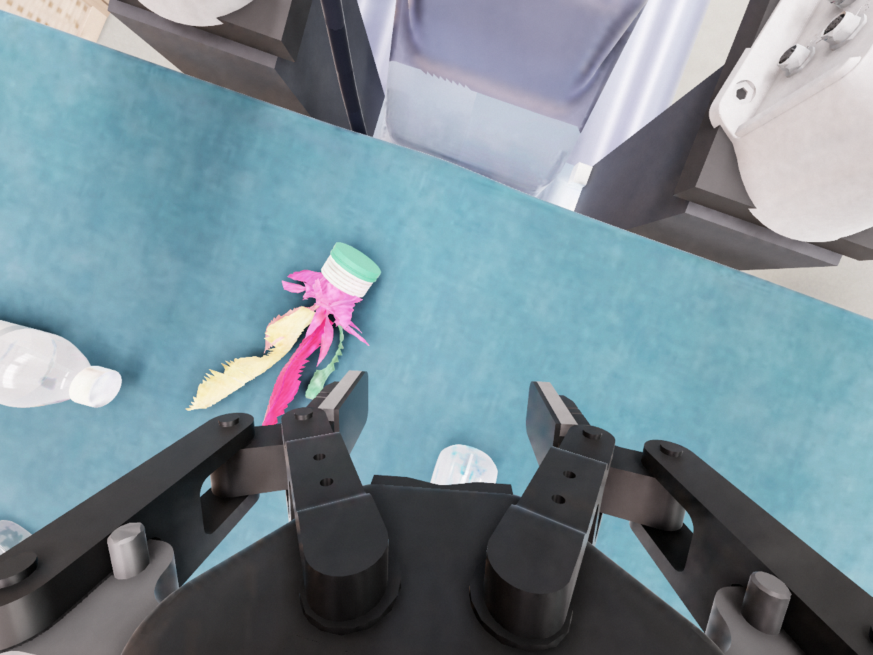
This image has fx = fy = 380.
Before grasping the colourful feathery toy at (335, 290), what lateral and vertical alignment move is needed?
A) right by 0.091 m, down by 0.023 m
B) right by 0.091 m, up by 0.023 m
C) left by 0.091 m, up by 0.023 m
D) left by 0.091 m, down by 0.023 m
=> C
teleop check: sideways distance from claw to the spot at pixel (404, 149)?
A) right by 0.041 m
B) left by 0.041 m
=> B
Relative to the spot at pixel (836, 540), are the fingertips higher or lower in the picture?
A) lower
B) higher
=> B
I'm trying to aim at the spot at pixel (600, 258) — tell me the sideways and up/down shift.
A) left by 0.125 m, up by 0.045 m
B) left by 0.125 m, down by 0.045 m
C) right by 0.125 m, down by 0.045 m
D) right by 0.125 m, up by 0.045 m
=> D
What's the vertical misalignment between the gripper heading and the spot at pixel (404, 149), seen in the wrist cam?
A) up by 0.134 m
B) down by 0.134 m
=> A
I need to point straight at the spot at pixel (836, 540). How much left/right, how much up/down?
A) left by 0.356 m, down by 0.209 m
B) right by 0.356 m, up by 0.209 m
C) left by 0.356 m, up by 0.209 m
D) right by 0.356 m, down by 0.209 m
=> D
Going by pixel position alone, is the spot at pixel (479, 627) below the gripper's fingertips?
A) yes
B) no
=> A
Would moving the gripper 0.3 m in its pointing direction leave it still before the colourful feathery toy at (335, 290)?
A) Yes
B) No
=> B
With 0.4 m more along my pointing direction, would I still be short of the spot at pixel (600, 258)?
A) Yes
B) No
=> B
